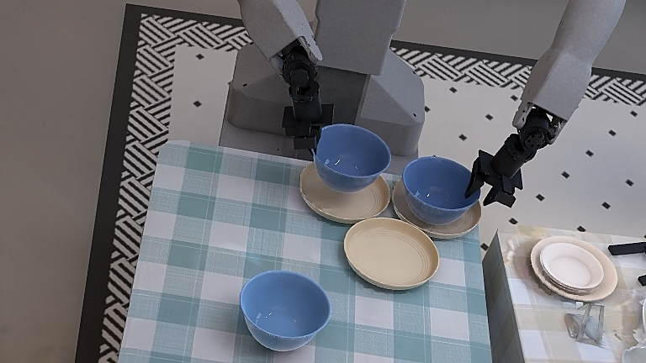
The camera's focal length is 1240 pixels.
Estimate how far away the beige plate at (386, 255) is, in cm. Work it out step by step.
Actual span ≈ 19.6 cm
Opposite edges: (347, 232), (433, 274)
Span in the image = sqrt((433 - 347)^2 + (274 - 232)^2) = 96 px
Depth = focal length * actual span / span in the image = 1240 * 19.6 / 96 = 253.2 cm
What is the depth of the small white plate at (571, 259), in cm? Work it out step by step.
Actual span ≈ 13.9 cm
Opposite edges: (542, 253), (602, 278)
Span in the image = sqrt((602 - 542)^2 + (278 - 253)^2) = 65 px
Depth = focal length * actual span / span in the image = 1240 * 13.9 / 65 = 265.2 cm
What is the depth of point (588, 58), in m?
2.461
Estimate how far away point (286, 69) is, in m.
2.409
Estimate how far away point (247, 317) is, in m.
2.231
